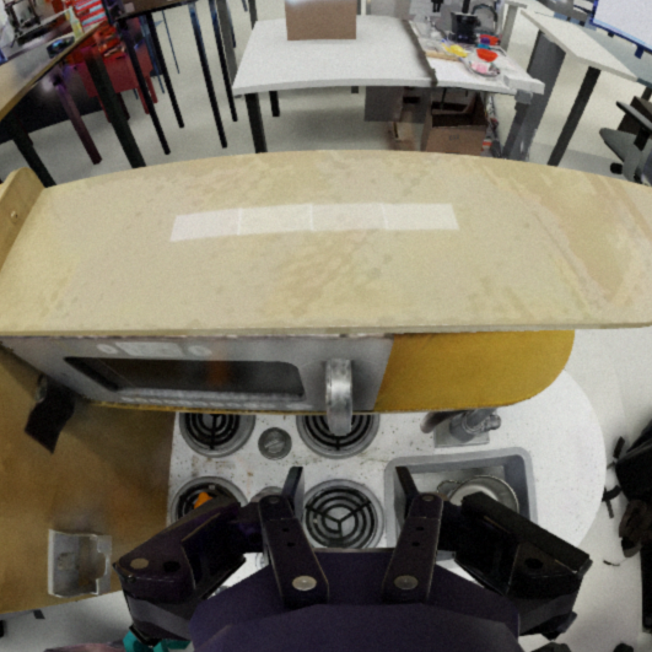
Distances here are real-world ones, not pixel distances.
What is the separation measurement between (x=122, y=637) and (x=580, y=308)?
1462mm

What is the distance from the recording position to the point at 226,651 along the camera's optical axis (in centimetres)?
4.2

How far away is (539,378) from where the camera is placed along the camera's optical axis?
35.8cm

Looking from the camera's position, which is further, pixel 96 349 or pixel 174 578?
pixel 96 349

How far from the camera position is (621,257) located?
216mm

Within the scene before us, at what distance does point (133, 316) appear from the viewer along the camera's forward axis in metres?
0.207

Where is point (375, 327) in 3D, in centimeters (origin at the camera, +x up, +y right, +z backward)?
(-0.1, 2.6, -19.9)

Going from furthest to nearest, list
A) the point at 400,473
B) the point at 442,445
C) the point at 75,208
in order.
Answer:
the point at 442,445 > the point at 75,208 > the point at 400,473

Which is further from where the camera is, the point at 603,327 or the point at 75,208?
the point at 75,208

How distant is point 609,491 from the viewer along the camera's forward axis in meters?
0.948

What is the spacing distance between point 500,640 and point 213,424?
0.594 m

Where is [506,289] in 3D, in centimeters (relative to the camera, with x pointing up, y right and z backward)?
(2.2, 10.7, -20.6)

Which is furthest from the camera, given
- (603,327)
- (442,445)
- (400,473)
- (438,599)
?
(442,445)

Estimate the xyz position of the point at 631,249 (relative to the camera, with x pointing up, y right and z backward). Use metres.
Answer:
(0.059, 0.234, -0.220)

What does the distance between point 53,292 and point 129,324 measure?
0.081m

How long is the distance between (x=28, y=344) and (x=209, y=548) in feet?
0.755

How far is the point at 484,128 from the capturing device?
4.477 feet

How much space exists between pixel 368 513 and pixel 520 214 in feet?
1.526

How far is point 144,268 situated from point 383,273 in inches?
5.95

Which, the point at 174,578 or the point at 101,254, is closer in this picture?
the point at 174,578

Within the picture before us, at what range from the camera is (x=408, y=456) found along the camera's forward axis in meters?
0.562

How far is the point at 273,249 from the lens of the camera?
0.737ft

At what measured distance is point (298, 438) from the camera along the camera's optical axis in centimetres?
58.3
